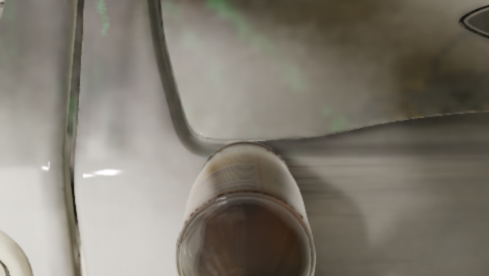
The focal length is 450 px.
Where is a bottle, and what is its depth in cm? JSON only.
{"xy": [253, 207], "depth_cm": 19.9}
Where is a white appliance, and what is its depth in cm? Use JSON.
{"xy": [452, 30], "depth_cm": 34.7}
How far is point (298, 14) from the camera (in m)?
0.350
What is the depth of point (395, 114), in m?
0.329
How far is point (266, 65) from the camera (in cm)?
34.2
